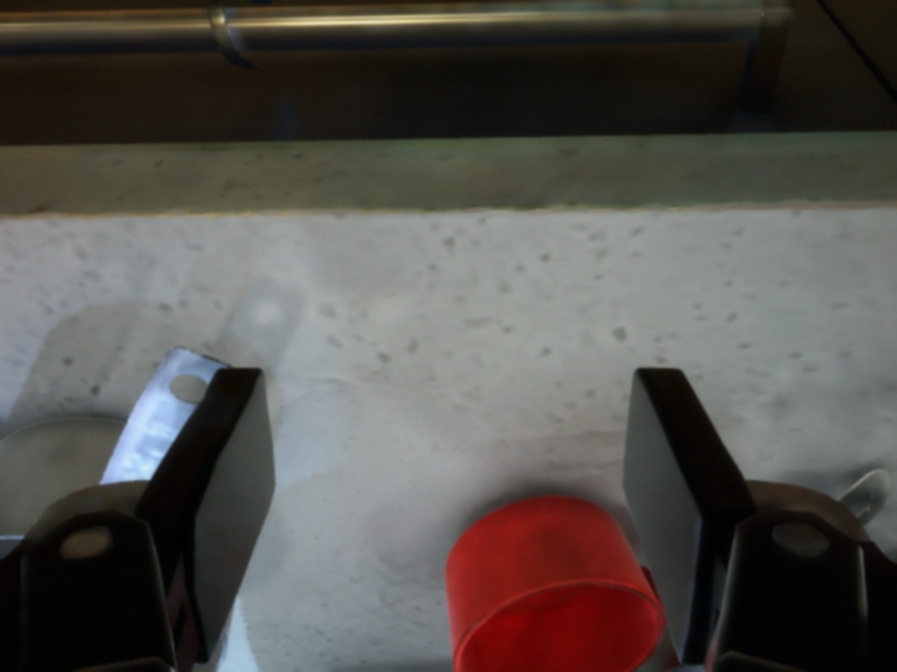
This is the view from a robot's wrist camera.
Quick one: lateral offset from the jaws to the surface at x=334, y=109? Left 3.6cm
Quick one: lateral offset from the jaws to the surface at x=679, y=158? Right 5.7cm
Quick one: lateral offset from the jaws to the surface at x=693, y=88? Right 7.8cm
Distance the end effector must still advance to draw level with the surface at x=693, y=88? Approximately 16.6cm
